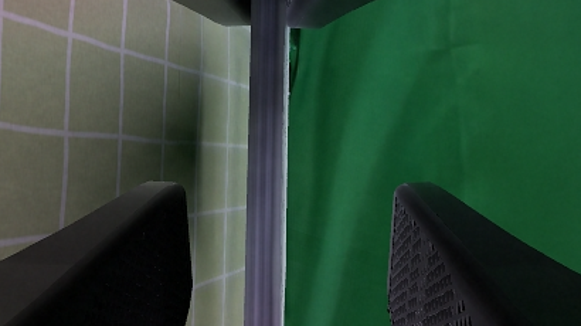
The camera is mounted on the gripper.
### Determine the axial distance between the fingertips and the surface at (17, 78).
around 6 inches

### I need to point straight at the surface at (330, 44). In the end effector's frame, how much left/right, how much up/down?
right 1 inch, then down 2 inches

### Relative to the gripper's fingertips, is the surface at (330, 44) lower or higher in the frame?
higher

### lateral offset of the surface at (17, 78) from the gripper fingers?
left 5 inches

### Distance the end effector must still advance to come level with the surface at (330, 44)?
around 17 inches

